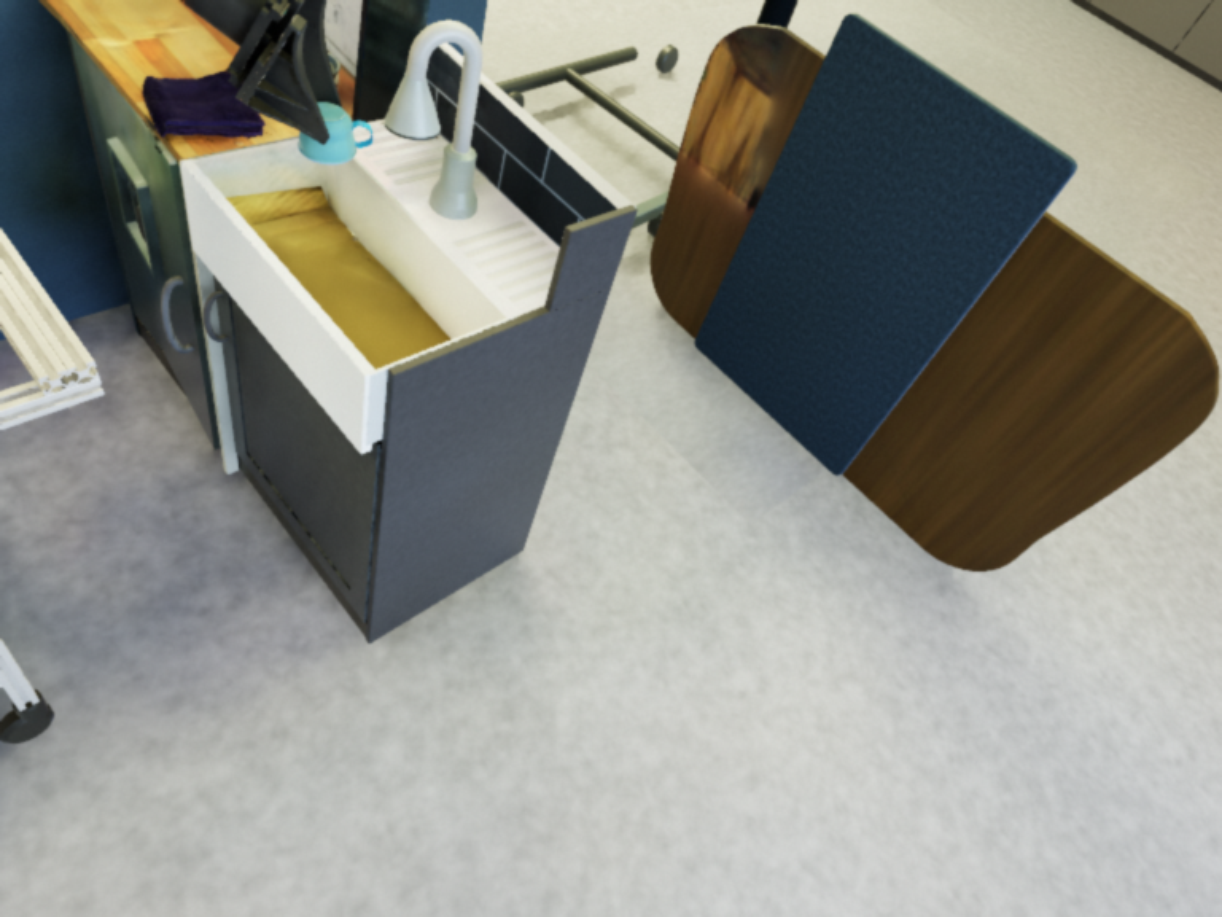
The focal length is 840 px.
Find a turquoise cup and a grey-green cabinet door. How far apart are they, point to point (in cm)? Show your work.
Turquoise cup: at (344, 126), depth ≈ 83.1 cm
Grey-green cabinet door: at (172, 319), depth ≈ 112.9 cm
Difference across the image ≈ 35.5 cm
Depth difference = 112.9 − 83.1 = 29.8 cm
Straight-line distance = √(difference across the image² + depth difference²) = √(35.5² + 29.8²) = 46.3 cm
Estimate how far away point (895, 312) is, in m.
1.338
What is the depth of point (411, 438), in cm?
83.4
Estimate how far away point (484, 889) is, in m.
0.990
